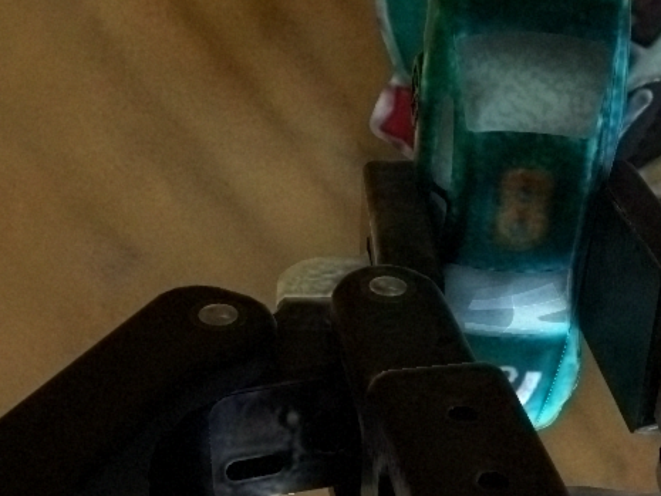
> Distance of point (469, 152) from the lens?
5.8 inches.
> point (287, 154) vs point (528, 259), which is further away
Point (287, 154) sits farther back.
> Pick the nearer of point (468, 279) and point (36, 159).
That's point (468, 279).
